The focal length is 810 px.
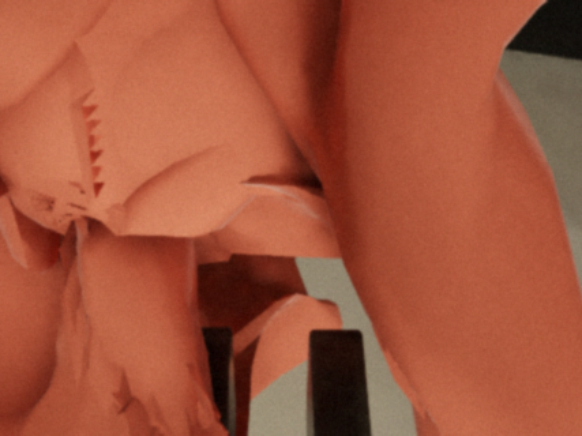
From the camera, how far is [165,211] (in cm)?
9.1

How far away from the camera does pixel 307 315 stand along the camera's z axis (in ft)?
0.608

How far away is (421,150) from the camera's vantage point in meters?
0.069

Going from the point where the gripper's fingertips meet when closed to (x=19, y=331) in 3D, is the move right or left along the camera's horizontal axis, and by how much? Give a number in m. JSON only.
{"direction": "left", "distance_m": 0.037}

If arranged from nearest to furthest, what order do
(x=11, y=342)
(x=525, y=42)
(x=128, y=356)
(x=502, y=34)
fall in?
(x=502, y=34)
(x=128, y=356)
(x=11, y=342)
(x=525, y=42)

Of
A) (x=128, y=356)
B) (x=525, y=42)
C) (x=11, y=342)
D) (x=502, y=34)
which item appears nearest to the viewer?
(x=502, y=34)

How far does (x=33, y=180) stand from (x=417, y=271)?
5.0 cm

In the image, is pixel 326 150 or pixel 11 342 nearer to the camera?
pixel 326 150

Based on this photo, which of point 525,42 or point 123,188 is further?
point 525,42

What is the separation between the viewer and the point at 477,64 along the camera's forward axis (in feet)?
0.229

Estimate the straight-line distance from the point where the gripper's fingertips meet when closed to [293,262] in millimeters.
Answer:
84

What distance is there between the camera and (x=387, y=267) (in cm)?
7.3

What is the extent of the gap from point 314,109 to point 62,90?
30mm

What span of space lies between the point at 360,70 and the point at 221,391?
0.150ft

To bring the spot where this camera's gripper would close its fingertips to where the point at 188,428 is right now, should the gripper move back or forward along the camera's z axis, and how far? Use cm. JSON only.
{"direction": "back", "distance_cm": 2.4}

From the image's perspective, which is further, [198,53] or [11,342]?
[11,342]

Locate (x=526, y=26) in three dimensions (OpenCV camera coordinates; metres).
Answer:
(0.494, -0.401, 1.707)

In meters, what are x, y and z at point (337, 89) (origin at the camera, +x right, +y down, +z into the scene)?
(0.004, -0.012, 0.074)

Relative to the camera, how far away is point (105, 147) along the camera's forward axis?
92mm

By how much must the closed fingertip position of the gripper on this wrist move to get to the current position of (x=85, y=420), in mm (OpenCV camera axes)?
(-22, 3, -18)

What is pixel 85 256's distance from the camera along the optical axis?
0.096 metres

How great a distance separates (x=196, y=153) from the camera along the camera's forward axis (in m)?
0.091

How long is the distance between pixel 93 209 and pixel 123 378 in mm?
20

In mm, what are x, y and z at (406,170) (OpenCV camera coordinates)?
(10, -4, 70)

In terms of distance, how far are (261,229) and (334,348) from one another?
0.70 inches

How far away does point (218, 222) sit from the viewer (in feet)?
0.305
